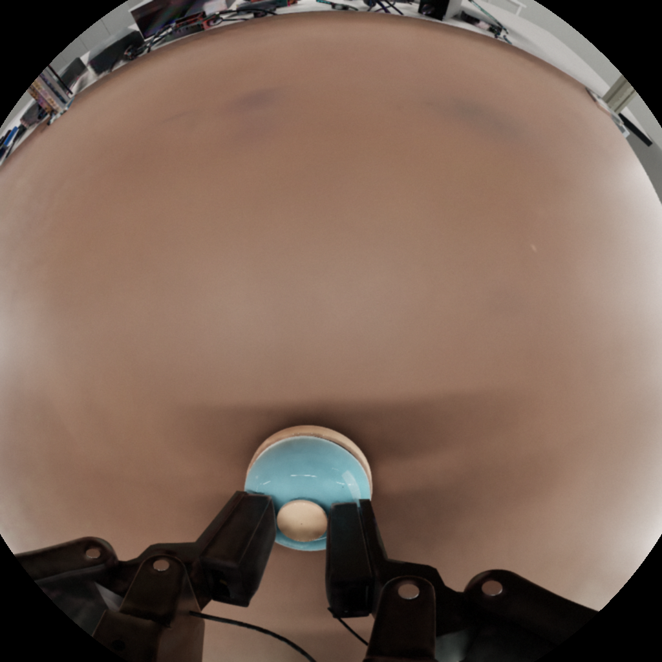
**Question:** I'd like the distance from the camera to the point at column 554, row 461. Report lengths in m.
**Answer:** 0.128 m.

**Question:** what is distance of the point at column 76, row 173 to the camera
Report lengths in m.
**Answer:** 0.167 m.

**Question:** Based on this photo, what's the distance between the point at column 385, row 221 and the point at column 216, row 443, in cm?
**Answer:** 16.4 cm.

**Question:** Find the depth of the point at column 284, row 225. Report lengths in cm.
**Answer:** 15.1 cm.

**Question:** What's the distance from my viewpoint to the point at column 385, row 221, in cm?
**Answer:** 15.1 cm.

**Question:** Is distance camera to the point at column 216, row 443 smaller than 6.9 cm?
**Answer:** No.

